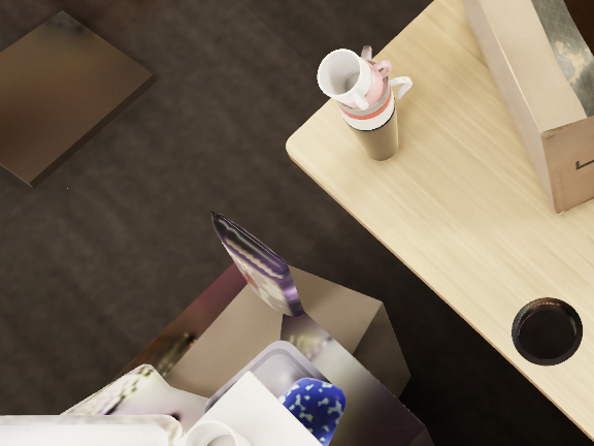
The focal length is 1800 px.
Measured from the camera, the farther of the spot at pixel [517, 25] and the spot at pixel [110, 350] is the spot at pixel [110, 350].
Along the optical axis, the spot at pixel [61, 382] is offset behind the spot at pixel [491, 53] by 0.97 m.
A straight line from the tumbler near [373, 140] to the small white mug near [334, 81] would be 0.13 m long.
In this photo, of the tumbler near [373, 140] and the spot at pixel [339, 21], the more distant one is the spot at pixel [339, 21].
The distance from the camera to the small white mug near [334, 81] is 2.31 m.
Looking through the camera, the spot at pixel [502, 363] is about 3.20 m away.
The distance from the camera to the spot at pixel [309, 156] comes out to 2.51 m.
